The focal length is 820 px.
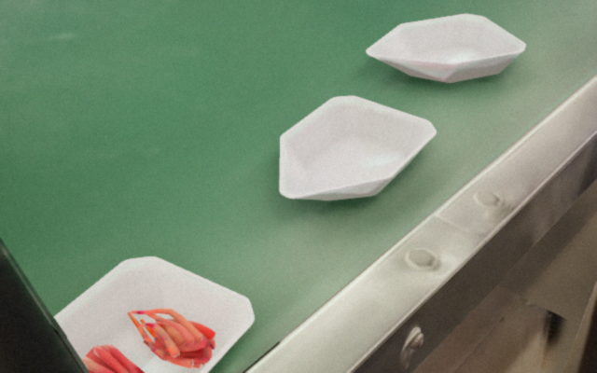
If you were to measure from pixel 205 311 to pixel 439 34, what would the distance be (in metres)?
0.395

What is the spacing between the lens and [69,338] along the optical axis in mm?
400

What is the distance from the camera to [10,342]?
0.068 metres

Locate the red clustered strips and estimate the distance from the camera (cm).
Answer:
(193, 338), 39.5 cm

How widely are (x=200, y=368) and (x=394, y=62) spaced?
13.40 inches

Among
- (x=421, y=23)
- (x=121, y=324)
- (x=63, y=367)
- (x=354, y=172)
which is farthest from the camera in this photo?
(x=421, y=23)

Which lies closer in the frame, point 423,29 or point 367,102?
point 367,102

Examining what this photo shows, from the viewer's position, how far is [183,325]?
1.333 ft

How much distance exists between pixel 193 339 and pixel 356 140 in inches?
9.44

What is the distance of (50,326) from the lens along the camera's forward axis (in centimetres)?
7.6

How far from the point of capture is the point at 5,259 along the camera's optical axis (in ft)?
0.254

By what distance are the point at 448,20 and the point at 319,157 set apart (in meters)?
0.229

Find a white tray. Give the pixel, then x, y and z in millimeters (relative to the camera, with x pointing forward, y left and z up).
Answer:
(385, 139), at (583, -62, 34)

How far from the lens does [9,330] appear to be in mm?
69

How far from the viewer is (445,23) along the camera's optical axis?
2.359ft

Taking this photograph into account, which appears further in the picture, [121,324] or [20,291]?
[121,324]

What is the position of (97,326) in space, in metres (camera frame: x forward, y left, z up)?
(0.414, 0.102, -0.071)

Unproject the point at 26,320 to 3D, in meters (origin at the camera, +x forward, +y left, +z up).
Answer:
(0.072, 0.024, -0.012)

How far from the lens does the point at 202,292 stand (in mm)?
423
